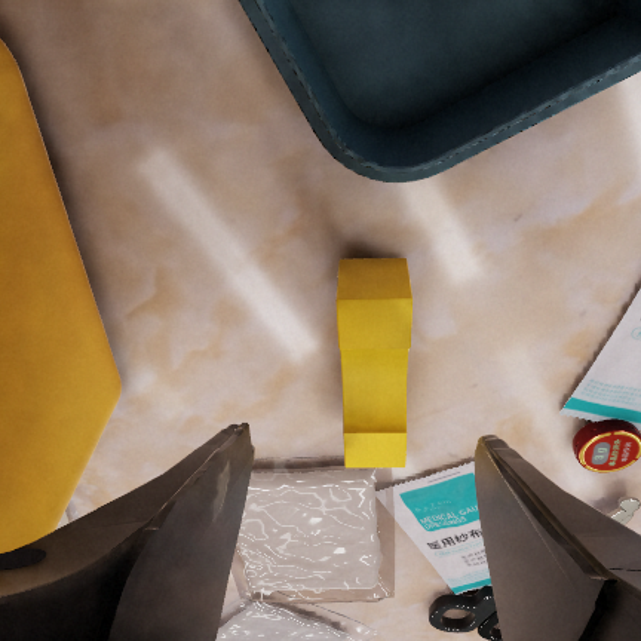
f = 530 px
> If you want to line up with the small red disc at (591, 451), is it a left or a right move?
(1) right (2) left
1
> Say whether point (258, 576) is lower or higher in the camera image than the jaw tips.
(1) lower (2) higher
1
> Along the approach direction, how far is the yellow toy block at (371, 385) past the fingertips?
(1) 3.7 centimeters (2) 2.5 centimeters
1
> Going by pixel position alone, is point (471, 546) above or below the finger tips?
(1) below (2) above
1
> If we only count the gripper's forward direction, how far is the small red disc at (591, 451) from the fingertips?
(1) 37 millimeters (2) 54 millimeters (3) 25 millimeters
1
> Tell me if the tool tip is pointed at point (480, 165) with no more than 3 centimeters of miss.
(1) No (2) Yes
1
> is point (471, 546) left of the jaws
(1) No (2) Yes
1
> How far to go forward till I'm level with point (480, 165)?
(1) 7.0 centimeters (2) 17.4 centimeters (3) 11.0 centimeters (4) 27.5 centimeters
1
